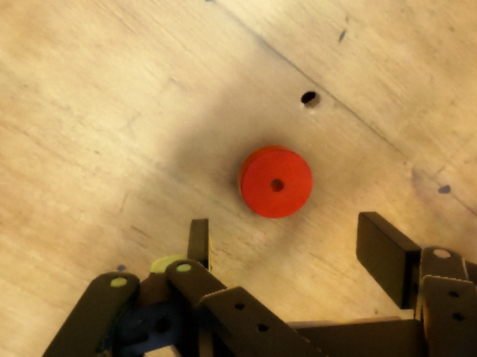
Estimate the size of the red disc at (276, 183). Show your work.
True size: about 3.7 cm
Endpoints: (248, 155), (300, 207)
Size in the image = sqrt((300 - 248)^2 + (207 - 155)^2) = 74 px
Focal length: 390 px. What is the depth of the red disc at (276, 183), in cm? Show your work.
Depth = focal length * true size / size in the image = 390 * 3.7 / 74 = 19.5 cm
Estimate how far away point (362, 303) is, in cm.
22.8
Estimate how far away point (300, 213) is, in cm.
21.0
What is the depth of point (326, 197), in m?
0.21
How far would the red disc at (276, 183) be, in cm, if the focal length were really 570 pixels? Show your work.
Depth = focal length * true size / size in the image = 570 * 3.7 / 74 = 28.5 cm
